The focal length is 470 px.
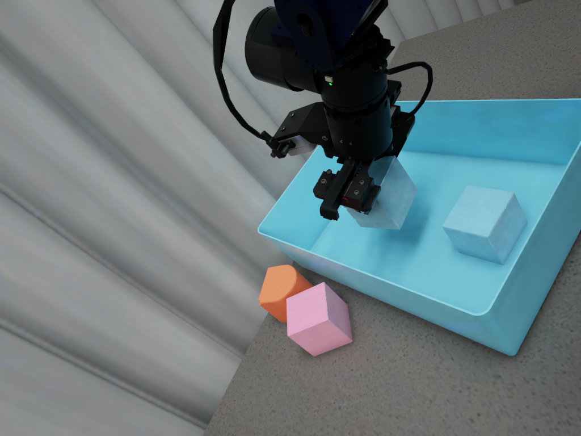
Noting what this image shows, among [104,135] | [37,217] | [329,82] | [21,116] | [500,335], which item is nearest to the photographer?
[329,82]

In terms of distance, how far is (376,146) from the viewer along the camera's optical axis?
0.421 m

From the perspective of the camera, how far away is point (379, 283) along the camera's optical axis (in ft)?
1.565

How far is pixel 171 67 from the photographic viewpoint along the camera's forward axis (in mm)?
602

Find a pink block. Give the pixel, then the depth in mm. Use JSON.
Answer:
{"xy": [315, 325], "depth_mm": 530}

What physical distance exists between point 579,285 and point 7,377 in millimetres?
559

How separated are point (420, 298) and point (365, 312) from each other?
14.3cm

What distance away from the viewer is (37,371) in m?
0.476

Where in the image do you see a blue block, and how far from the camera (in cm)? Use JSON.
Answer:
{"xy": [488, 215], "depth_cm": 48.1}

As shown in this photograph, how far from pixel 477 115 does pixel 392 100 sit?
5.35 inches

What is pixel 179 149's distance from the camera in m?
0.588

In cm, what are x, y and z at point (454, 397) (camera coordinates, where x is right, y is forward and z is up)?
(15.7, 44.9, -17.2)

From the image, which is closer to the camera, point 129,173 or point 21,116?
point 21,116

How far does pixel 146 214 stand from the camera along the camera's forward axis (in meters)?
0.557

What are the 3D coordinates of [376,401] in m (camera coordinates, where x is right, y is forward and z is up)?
(0.091, 0.493, -0.193)

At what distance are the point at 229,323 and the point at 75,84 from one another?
36.4 cm

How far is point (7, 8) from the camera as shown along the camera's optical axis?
0.472 m

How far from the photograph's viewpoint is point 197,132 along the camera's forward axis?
603 mm

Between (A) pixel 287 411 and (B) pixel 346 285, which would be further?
(B) pixel 346 285
